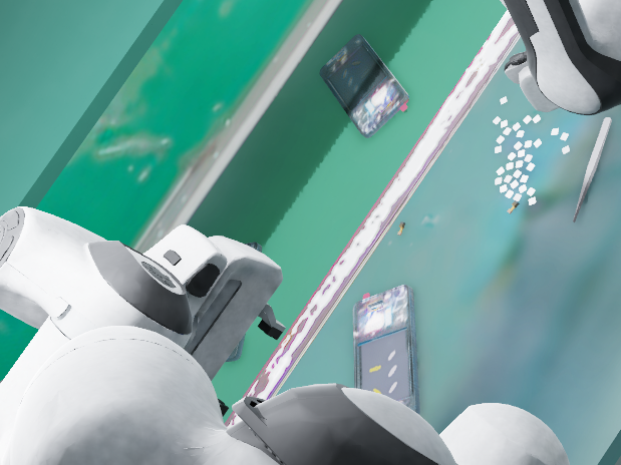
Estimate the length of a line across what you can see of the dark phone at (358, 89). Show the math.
Physical size ≈ 8.8 cm
Endpoints: (340, 104), (387, 67)
Size in the image = √((387 − 340)² + (104 − 67)²) = 60 px
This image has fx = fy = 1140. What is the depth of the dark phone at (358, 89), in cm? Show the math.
Distance = focal length × physical size ÷ size in the image = 1140 × 8.8 ÷ 60 = 167.2 cm
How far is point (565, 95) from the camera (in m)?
1.053
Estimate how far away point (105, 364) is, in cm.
57.3
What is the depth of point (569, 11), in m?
0.968
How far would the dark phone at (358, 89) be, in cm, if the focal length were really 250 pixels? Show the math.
Distance = focal length × physical size ÷ size in the image = 250 × 8.8 ÷ 60 = 36.7 cm
